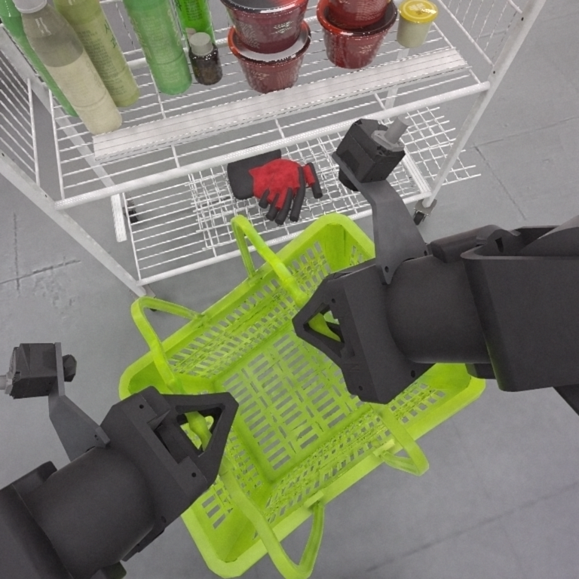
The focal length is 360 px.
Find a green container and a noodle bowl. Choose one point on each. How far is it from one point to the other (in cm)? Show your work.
Green container: pixel (172, 71), depth ≈ 52.6 cm
Noodle bowl: pixel (283, 70), depth ≈ 51.4 cm
Gap in the image plane ≈ 16.4 cm
Depth gap = 52.6 − 51.4 = 1.2 cm
Straight-line distance = √(gap in the image plane² + depth gap²) = √(16.4² + 1.2²) = 16.4 cm
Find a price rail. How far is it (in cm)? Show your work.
Position in the image: (151, 133)
Opposite edges: (94, 148), (460, 56)
Apparent size = √((460 − 94)² + (148 − 56)²) = 377 px
Actual size ≈ 58.6 cm
Depth = focal length × actual size ÷ apparent size = 360 × 58.6 ÷ 377 = 56.0 cm
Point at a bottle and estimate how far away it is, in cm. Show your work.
Position in the image: (77, 71)
Opposite edges: (50, 74), (85, 50)
Apparent size = √((85 − 50)² + (74 − 50)²) = 42 px
Actual size ≈ 5.2 cm
Depth = focal length × actual size ÷ apparent size = 360 × 5.2 ÷ 42 = 44.6 cm
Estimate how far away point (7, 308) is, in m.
0.84
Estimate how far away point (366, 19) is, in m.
0.51
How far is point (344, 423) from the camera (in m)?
0.54
